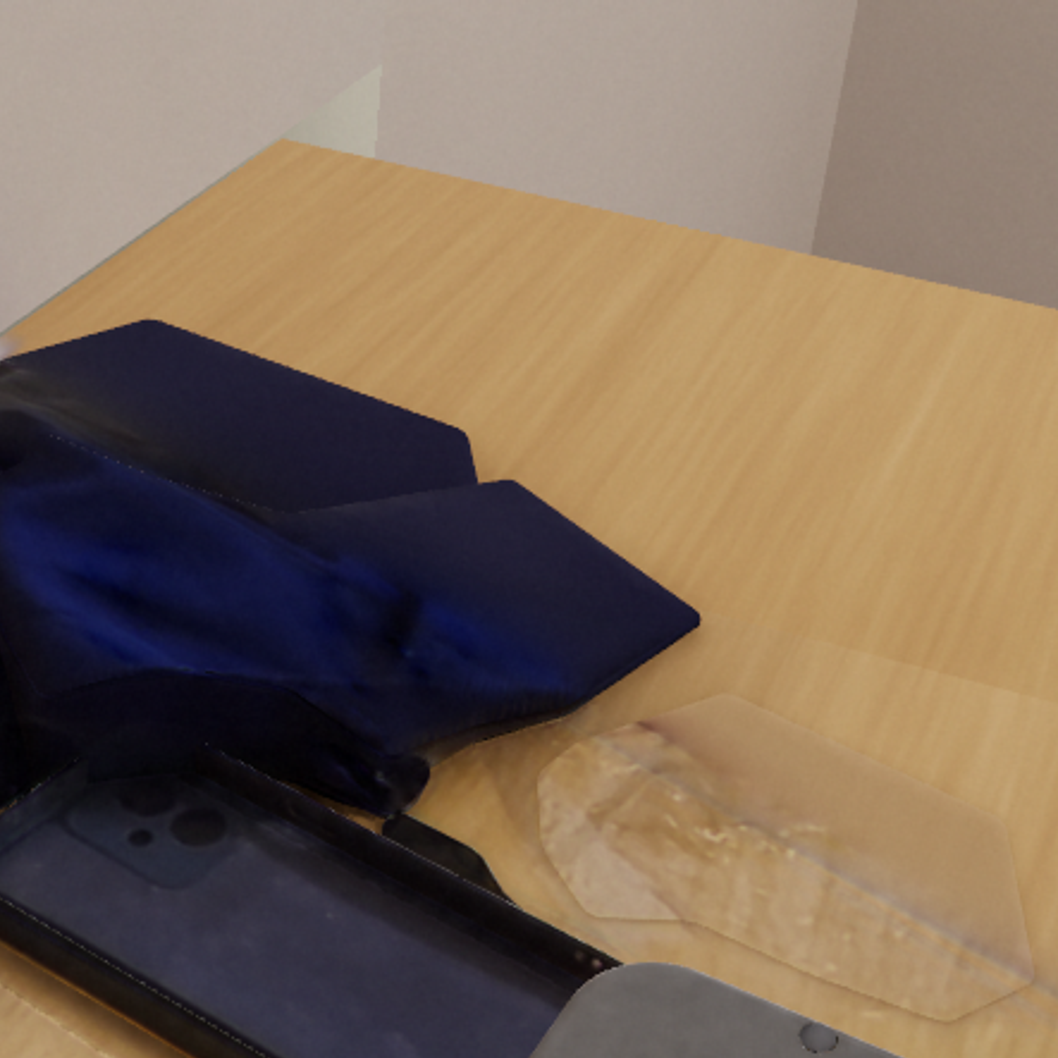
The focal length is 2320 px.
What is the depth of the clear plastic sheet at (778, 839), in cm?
60.0
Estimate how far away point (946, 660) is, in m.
0.69
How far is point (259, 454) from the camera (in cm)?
68.5
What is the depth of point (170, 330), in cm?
73.7
